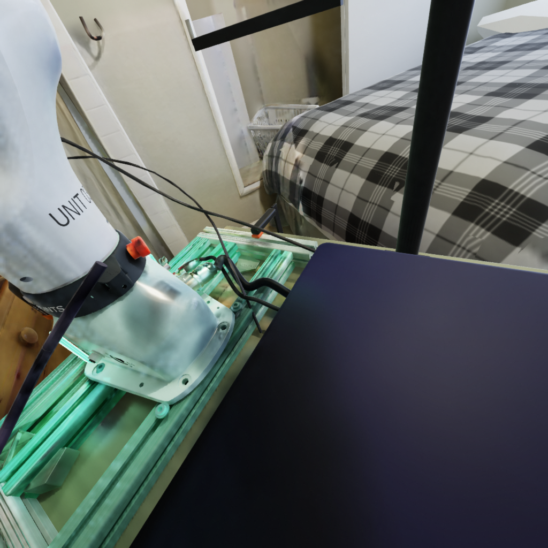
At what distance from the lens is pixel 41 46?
21.2 centimetres

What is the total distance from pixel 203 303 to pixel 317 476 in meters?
0.249

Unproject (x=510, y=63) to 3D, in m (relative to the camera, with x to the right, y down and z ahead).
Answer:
(1.081, -0.963, 1.151)

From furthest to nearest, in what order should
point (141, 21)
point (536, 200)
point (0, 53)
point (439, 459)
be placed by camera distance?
point (141, 21)
point (536, 200)
point (0, 53)
point (439, 459)

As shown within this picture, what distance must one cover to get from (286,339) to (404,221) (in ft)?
0.918

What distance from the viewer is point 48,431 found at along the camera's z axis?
30.7cm

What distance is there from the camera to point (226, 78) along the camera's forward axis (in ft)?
5.207

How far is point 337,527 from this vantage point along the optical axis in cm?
9.6

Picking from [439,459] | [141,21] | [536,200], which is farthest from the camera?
[141,21]

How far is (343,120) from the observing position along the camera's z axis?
118.5 centimetres

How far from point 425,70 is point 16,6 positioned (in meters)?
0.342

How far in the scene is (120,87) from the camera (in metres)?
1.164

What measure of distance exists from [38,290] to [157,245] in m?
1.553

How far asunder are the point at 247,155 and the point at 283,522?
208.6 cm

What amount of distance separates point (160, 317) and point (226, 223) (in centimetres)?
158.7

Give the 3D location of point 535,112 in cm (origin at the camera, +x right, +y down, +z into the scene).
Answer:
(83.2, -51.5, 80.0)

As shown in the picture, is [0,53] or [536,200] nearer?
[0,53]

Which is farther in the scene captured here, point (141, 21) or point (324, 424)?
point (141, 21)

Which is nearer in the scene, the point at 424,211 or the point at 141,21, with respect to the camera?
the point at 424,211

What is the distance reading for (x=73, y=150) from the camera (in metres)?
1.136

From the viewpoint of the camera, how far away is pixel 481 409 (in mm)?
112

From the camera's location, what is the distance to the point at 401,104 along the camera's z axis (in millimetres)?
1117

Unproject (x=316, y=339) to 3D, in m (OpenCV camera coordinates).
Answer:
(0.026, 0.040, 0.154)
